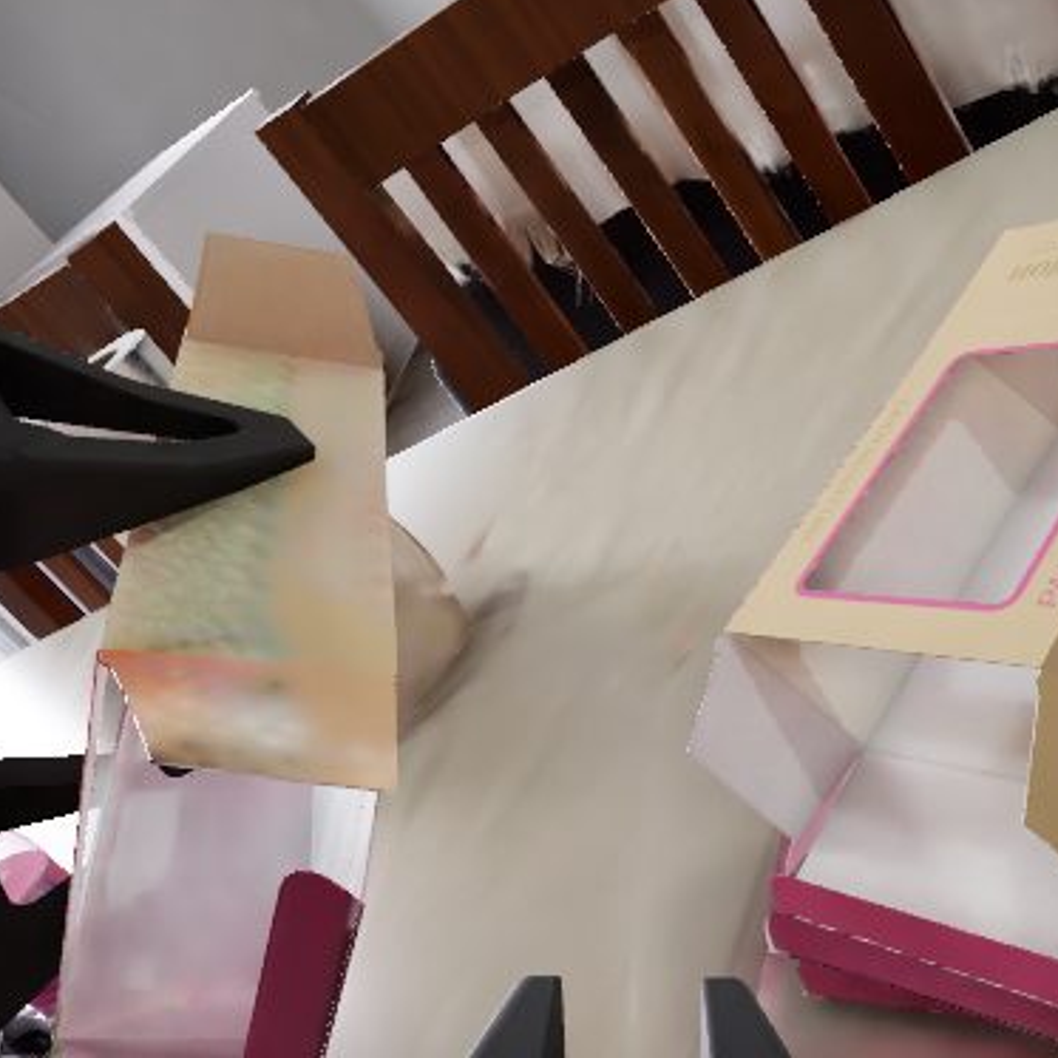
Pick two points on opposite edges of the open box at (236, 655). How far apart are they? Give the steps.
Real size ≈ 4.7 cm
Edges: (99, 640), (396, 674)
Size in pixels = √((396 − 99)² + (674 − 640)²) = 299 px
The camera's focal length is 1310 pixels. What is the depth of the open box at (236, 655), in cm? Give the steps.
Depth = focal length × real size ÷ size in pixels = 1310 × 4.7 ÷ 299 = 20.6 cm
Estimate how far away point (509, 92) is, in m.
0.891
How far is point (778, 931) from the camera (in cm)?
33.9
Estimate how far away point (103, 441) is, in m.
0.226
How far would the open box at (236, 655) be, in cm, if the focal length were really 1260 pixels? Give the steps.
Depth = focal length × real size ÷ size in pixels = 1260 × 4.7 ÷ 299 = 19.8 cm
